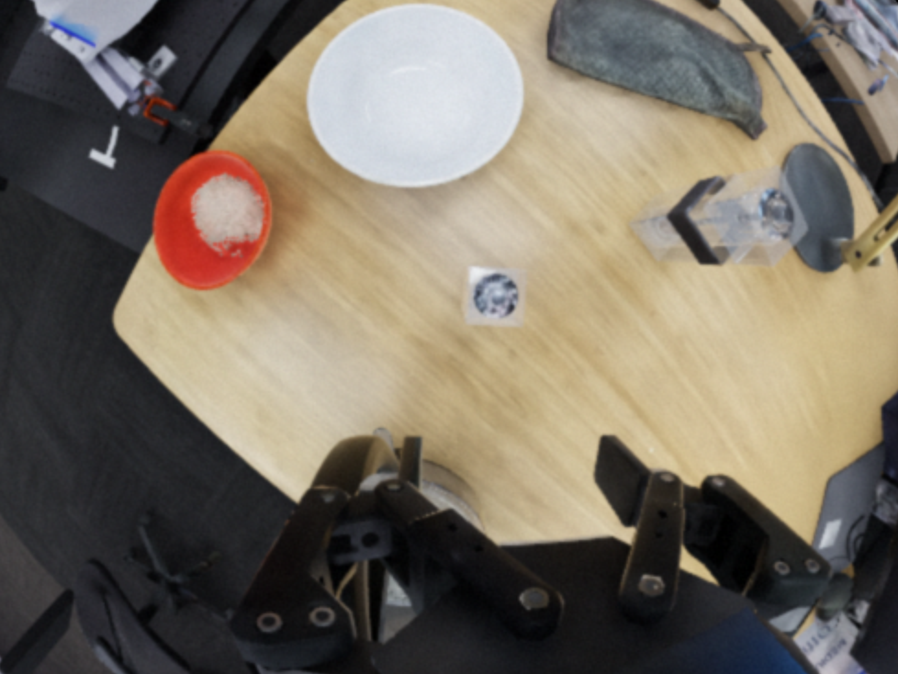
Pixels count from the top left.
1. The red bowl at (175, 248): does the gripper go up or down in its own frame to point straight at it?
up
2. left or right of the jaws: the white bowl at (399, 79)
left
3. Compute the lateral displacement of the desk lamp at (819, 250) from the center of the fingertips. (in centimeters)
right 39.0 centimeters
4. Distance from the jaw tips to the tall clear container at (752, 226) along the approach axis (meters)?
0.025 meters
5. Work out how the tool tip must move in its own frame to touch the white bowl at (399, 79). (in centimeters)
left 6.1 centimeters, up 23.6 centimeters and forward 17.5 centimeters
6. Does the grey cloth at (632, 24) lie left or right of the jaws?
right
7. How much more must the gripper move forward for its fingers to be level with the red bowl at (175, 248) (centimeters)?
14.7 centimeters
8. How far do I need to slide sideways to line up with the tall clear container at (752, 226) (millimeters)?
right 140 millimeters
